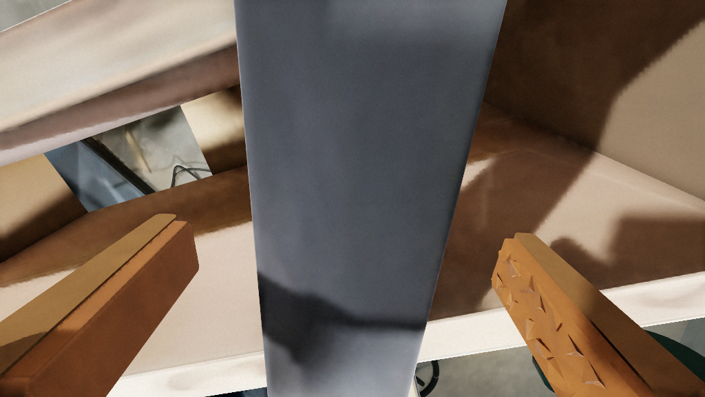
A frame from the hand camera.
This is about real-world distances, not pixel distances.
How far is the point at (565, 105) from the point at (504, 88)? Tell me briefly.
The distance is about 8.3 centimeters.

Say the depth of the point at (504, 88). Tell me briefly.
It's roughly 24.2 centimeters from the lens.

Seen from the camera, which is farther off, the point at (666, 142) or the point at (142, 27)? Tell me briefly.
the point at (666, 142)

If I'm looking through this camera, how far away is the point at (464, 186)? Tell me briefly.
Depth: 16.2 centimeters.

How far back from the lens is the point at (565, 105)? Tell me briefly.
Close to 16.7 centimeters.

Next, the distance between the point at (524, 6) and the point at (142, 27). Tell me briefly.
That's roughly 20.2 centimeters.

how far is the point at (464, 186) from the point at (144, 87) in real life
Tell me briefly.
Close to 14.1 centimeters.

